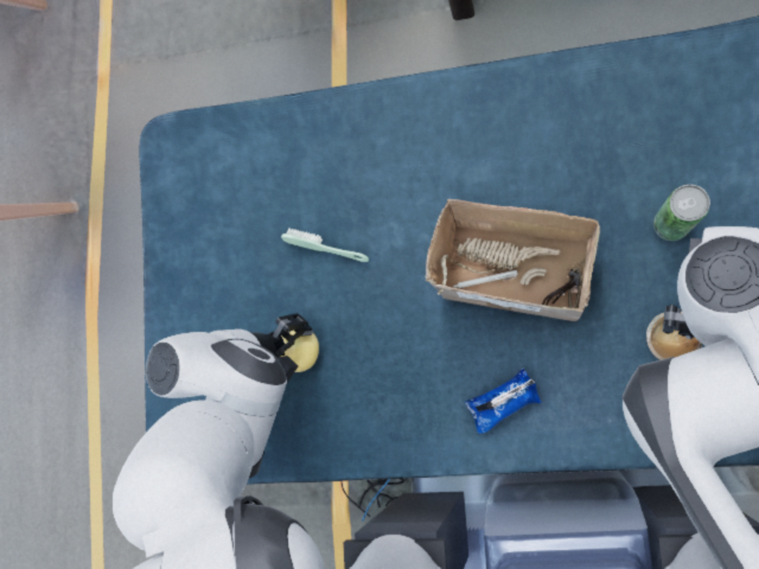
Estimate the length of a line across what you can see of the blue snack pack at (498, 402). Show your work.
Real size ≈ 11.5 cm
Edge pixels: (473, 416), (534, 384)
Apparent size = √((534 - 473)² + (416 - 384)²) = 69 px
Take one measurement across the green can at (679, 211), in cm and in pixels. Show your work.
Real size ≈ 5.7 cm
Edge pixels: (667, 199), (694, 226)
Apparent size = √((694 - 667)² + (226 - 199)²) = 38 px
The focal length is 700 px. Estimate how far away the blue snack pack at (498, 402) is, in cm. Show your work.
Depth = focal length × real size / apparent size = 700 × 11.5 / 69 = 116.7 cm
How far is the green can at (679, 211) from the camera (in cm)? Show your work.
Depth = focal length × real size / apparent size = 700 × 5.7 / 38 = 105.0 cm
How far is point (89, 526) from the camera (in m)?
2.110
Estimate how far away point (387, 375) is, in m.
1.213
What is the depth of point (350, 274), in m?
1.251
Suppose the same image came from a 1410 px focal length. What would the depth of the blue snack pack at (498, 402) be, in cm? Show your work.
Depth = focal length × real size / apparent size = 1410 × 11.5 / 69 = 235.0 cm
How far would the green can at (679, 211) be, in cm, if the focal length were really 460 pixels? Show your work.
Depth = focal length × real size / apparent size = 460 × 5.7 / 38 = 69.0 cm
